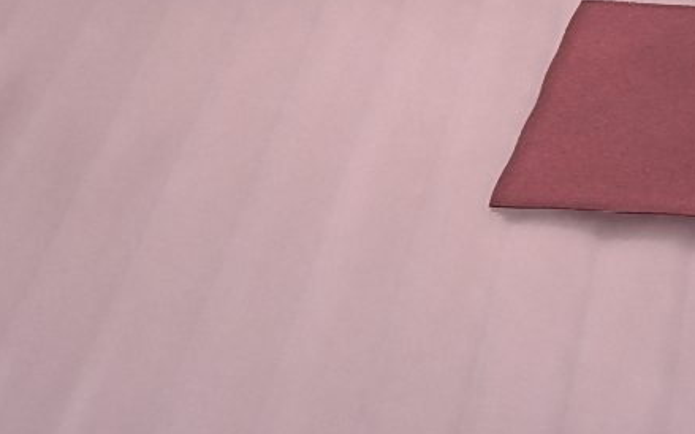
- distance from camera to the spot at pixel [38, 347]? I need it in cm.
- Approx. 45.0 centimetres
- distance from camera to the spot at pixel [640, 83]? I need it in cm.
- Approx. 48.8 centimetres
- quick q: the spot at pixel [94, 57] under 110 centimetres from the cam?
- Yes
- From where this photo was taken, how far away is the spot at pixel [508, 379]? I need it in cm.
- Approx. 42.2 centimetres
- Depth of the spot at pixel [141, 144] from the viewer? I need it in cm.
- Approx. 50.0 centimetres
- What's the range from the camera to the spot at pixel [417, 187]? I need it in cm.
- Approx. 47.4 centimetres
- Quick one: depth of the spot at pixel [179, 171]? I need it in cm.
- Approx. 49.1 centimetres
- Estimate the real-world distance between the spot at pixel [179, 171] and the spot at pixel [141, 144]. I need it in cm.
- Approx. 1.6 centimetres
